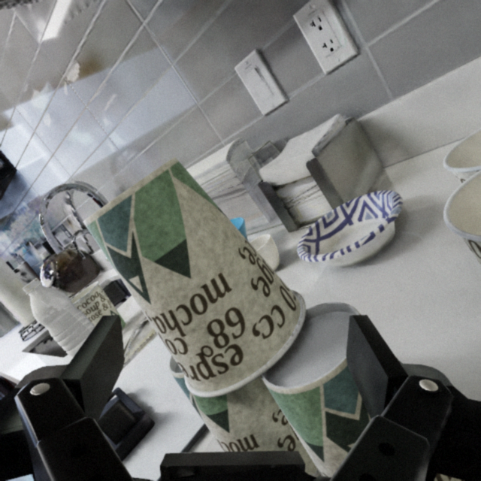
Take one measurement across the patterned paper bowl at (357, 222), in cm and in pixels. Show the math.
Actual size ≈ 13.3 cm
Endpoints: (301, 258), (401, 208)
Apparent size = sqrt((401 - 301)^2 + (258 - 208)^2) = 112 px
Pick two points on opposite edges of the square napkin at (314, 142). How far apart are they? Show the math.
Actual size ≈ 16.9 cm
Endpoints: (272, 185), (341, 115)
Apparent size = sqrt((341 - 272)^2 + (185 - 115)^2) = 98 px
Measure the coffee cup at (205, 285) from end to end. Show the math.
Actual size ≈ 11.5 cm
Endpoints: (134, 184), (265, 371)
Apparent size = sqrt((265 - 134)^2 + (371 - 184)^2) = 228 px
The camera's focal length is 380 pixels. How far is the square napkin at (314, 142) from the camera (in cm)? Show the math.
Distance from the camera = focal length * actual size / apparent size = 380 * 16.9 / 98 = 65.5 cm
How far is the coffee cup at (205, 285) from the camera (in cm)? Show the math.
Distance from the camera = focal length * actual size / apparent size = 380 * 11.5 / 228 = 19.2 cm
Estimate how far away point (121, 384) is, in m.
0.578
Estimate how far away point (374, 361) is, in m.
0.116
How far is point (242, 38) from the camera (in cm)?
73.9
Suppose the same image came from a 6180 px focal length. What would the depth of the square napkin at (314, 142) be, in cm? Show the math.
Distance from the camera = focal length * actual size / apparent size = 6180 * 16.9 / 98 = 1065.7 cm
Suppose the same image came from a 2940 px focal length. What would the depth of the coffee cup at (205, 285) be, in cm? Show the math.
Distance from the camera = focal length * actual size / apparent size = 2940 * 11.5 / 228 = 148.3 cm
